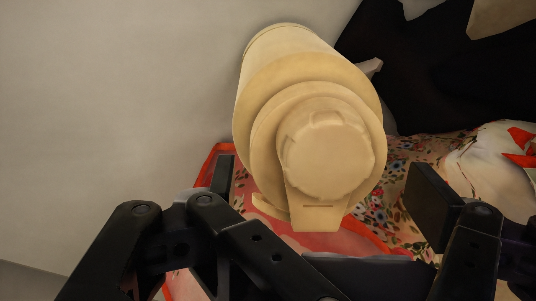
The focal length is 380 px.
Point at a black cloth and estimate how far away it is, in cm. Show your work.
Location: (458, 80)
Opposite edges: (431, 75), (508, 99)
Apparent span = sqrt((508 - 431)**2 + (99 - 75)**2) = 81 px
True span ~ 7.0 cm
Depth = focal length * true span / apparent span = 380 * 7.0 / 81 = 32.8 cm
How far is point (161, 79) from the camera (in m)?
0.401
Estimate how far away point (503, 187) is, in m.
0.272
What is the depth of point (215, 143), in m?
0.432
